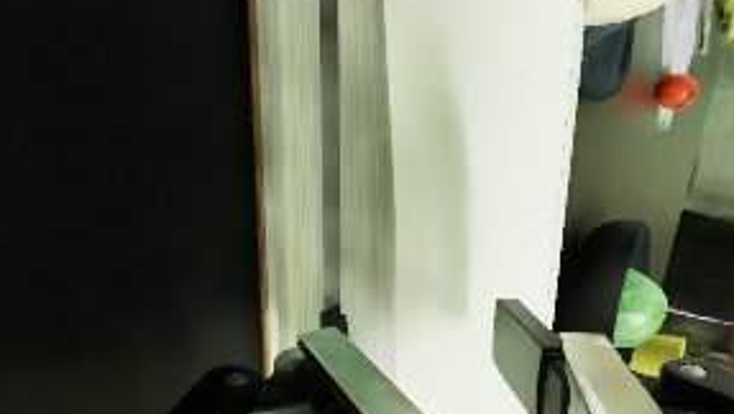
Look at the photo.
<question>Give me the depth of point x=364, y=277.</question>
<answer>14.1 cm.</answer>
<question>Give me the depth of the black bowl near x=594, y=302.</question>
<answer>45.4 cm.</answer>
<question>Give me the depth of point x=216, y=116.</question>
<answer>14.3 cm.</answer>
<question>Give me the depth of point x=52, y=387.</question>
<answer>11.1 cm.</answer>
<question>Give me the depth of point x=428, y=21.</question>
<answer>14.4 cm.</answer>
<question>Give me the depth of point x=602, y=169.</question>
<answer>56.7 cm.</answer>
